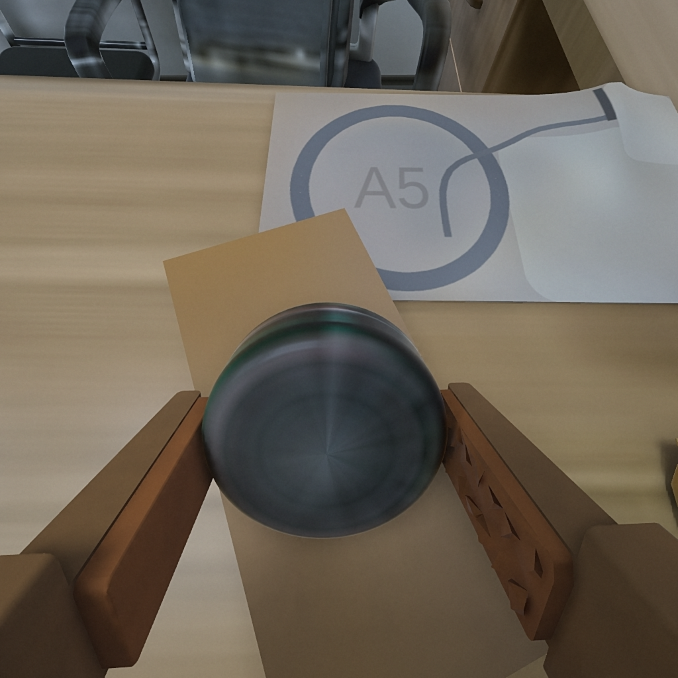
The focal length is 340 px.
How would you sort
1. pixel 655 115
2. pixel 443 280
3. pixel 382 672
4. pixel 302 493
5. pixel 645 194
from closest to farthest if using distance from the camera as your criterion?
pixel 302 493 → pixel 382 672 → pixel 443 280 → pixel 645 194 → pixel 655 115

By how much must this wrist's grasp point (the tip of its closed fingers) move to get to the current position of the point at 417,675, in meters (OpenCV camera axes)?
(0.021, 0.065, 0.016)

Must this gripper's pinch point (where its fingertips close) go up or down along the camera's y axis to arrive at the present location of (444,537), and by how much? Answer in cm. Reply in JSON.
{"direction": "down", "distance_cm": 3.9}

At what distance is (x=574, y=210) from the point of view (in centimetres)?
24.1

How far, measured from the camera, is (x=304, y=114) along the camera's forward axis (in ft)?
0.889

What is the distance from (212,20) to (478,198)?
0.774 metres

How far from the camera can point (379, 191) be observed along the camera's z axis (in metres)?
0.242

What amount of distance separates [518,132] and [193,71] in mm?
795

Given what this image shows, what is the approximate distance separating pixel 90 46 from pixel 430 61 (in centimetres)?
56.7

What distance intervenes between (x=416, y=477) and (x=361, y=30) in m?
1.053

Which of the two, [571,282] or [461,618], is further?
[571,282]

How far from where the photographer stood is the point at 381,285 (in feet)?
0.407

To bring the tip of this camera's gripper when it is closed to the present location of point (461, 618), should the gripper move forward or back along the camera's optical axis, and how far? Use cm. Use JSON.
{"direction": "forward", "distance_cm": 2.1}

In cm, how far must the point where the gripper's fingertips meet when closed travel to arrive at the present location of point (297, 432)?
1.4

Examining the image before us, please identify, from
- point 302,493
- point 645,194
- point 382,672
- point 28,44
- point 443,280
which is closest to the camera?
point 302,493

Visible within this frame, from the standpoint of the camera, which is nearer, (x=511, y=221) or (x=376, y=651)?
(x=376, y=651)

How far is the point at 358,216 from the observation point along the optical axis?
0.233 meters

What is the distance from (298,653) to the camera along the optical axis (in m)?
0.083

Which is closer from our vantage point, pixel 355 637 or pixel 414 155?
pixel 355 637

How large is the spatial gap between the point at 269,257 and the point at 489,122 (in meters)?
0.251

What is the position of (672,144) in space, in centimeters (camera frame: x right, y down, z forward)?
(26.1, -15.2, 26.8)

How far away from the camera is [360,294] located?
12.2cm

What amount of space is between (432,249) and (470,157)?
0.093 m

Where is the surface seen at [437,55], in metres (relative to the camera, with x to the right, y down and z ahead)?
(0.168, -0.482, 0.582)

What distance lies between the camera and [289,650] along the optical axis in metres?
0.083

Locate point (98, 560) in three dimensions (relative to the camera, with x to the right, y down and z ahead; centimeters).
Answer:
(-2.3, 2.1, 3.3)

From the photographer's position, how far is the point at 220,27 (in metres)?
0.688
